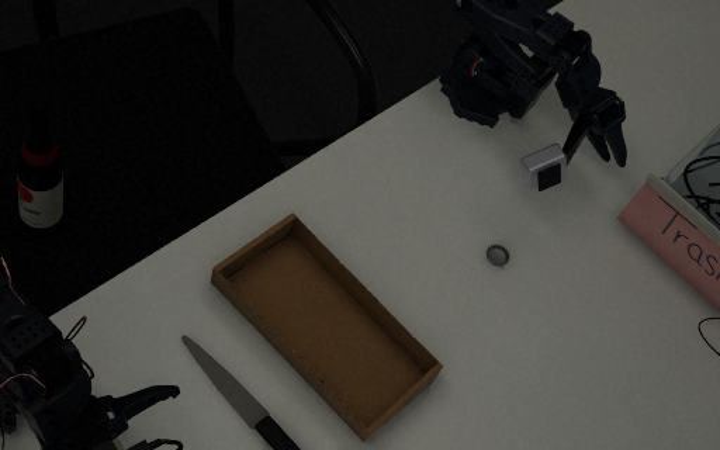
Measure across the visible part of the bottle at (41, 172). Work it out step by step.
Actual span ≈ 5.7 cm
Edges: (16, 172), (63, 172)
Span in the image = 63 - 16 = 47 px
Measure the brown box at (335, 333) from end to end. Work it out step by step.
Actual span ≈ 25.5 cm
Edges: (248, 242), (405, 406)
Span in the image = √((405 - 248)² + (406 - 242)²) = 227 px
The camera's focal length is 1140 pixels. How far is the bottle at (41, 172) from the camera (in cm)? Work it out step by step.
Depth = focal length · actual span / span in the image = 1140 · 5.7 / 47 = 138.3 cm
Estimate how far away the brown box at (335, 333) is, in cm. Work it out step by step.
Depth = focal length · actual span / span in the image = 1140 · 25.5 / 227 = 128.1 cm
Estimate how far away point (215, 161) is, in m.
1.702
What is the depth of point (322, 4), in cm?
149.8
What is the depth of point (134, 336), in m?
1.256
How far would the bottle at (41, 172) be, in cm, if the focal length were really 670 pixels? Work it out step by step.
Depth = focal length · actual span / span in the image = 670 · 5.7 / 47 = 81.3 cm
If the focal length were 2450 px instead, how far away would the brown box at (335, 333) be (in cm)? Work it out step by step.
Depth = focal length · actual span / span in the image = 2450 · 25.5 / 227 = 275.2 cm
